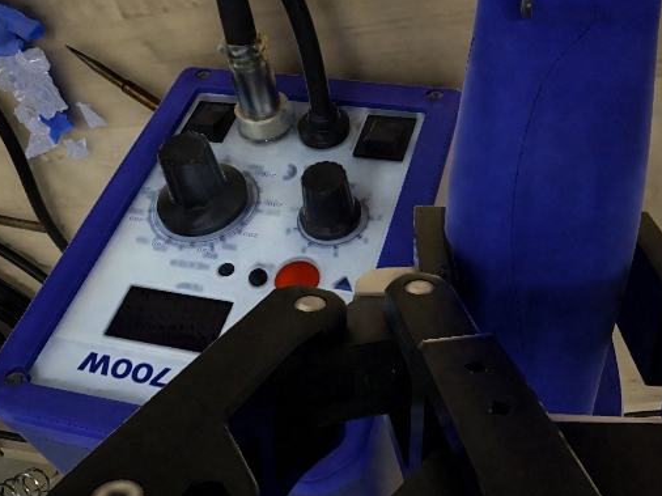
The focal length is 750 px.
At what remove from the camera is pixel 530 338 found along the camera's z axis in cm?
14.2

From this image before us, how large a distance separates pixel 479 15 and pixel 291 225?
93mm

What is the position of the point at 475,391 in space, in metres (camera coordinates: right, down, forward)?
(0.018, 0.018, 0.092)

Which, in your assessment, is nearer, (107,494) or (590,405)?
(107,494)

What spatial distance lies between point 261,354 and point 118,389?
90 mm

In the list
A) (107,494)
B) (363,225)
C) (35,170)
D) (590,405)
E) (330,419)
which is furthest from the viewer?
(35,170)

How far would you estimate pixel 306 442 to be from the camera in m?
0.125

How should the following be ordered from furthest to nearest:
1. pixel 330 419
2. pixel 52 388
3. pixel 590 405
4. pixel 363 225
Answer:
1. pixel 363 225
2. pixel 52 388
3. pixel 590 405
4. pixel 330 419

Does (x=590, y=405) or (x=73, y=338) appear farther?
(x=73, y=338)

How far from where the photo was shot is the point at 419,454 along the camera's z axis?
0.355 feet

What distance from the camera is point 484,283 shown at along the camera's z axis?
0.457 feet

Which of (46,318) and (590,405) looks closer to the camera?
(590,405)

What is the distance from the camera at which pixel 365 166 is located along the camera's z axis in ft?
0.734

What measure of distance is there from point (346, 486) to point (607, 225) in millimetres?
87

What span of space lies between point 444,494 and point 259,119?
0.530ft

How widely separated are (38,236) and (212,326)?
0.241 m

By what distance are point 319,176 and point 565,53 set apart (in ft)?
0.291

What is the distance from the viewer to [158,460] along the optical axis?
8.9 centimetres

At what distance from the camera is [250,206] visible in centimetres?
22.0

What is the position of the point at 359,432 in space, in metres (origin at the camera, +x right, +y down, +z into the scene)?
(0.006, 0.041, 0.166)

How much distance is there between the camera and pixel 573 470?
0.080 m

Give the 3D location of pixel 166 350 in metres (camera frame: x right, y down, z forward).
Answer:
(-0.042, 0.026, 0.191)

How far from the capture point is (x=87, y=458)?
0.089m
